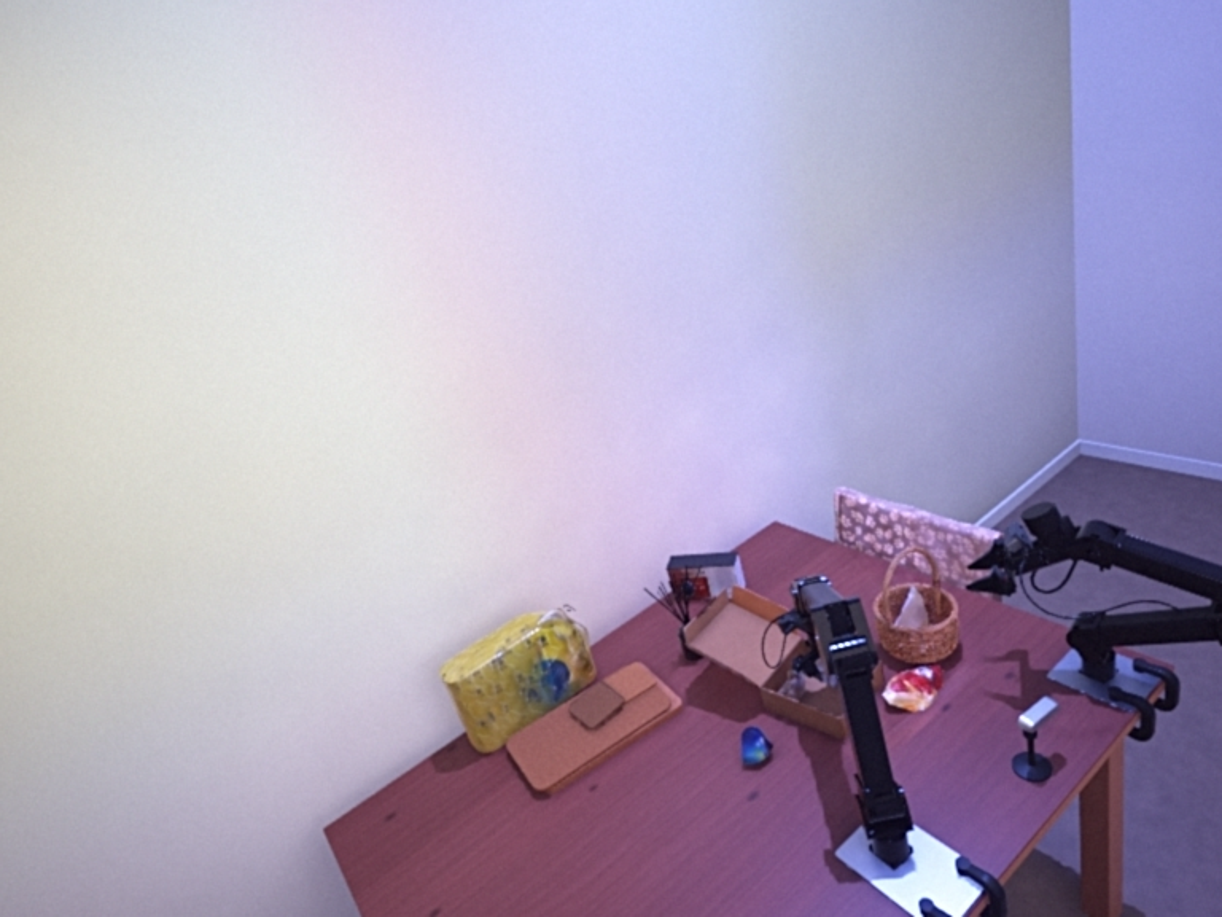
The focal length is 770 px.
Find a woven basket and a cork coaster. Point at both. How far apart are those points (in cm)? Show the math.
Woven basket: at (931, 648), depth ≈ 169.0 cm
Cork coaster: at (592, 699), depth ≈ 185.2 cm
Difference across the image ≈ 76.4 cm
Depth difference = 185.2 - 169.0 = 16.2 cm
Straight-line distance = √(difference across the image² + depth difference²) = √(76.4² + 16.2²) = 78.1 cm
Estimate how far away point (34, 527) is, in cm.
140.7
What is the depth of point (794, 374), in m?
2.456
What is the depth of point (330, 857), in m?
1.878
